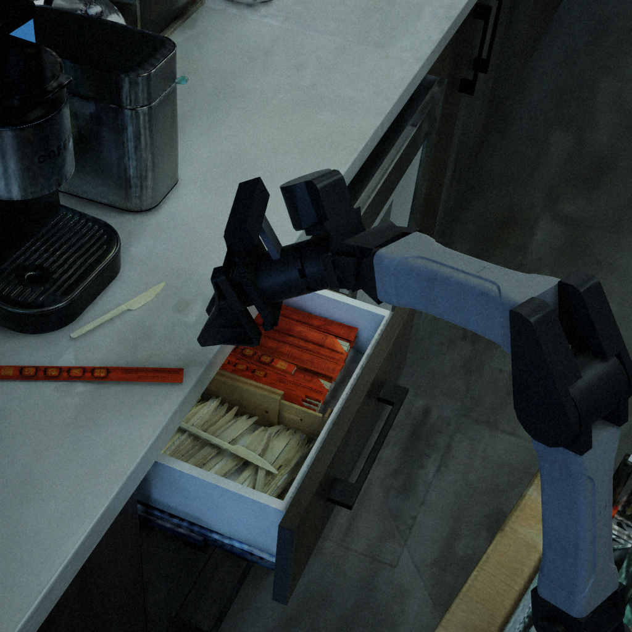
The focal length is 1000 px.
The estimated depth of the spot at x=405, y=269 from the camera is 94 centimeters.
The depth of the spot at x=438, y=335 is 254 centimeters.
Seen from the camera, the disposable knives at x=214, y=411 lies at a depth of 131 centimeters.
